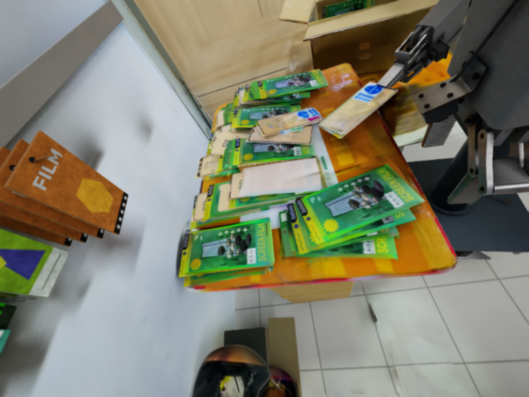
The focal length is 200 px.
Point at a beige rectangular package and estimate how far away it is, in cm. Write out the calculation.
Pixel: (360, 104)
Endpoints: (328, 132), (382, 87)
Span in pixels = sqrt((382 - 328)^2 + (132 - 87)^2) = 70 px
True span ≈ 15.8 cm
Depth = focal length * true span / span in pixels = 200 * 15.8 / 70 = 45.1 cm
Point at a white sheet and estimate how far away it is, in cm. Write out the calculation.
Pixel: (266, 174)
Endpoints: (241, 182), (319, 174)
Span in pixels = sqrt((319 - 241)^2 + (182 - 174)^2) = 78 px
True span ≈ 17.0 cm
Depth = focal length * true span / span in pixels = 200 * 17.0 / 78 = 43.6 cm
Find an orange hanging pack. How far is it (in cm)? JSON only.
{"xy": [62, 187], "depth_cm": 36.4}
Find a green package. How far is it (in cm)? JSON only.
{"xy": [254, 236], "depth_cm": 38.7}
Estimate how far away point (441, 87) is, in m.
0.180
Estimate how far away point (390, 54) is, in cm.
73.6
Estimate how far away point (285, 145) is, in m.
0.485
